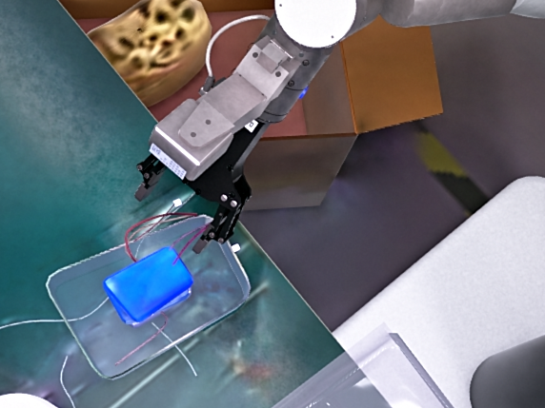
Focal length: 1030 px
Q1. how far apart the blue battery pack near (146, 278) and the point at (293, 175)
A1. 2.2 feet

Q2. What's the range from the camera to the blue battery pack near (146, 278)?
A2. 3.2 feet

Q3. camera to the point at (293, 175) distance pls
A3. 5.4 feet

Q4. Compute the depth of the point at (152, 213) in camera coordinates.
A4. 3.5 feet

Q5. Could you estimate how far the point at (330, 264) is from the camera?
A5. 6.0 feet

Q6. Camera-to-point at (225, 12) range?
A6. 6.3 feet

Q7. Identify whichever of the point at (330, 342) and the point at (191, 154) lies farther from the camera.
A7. The point at (330, 342)

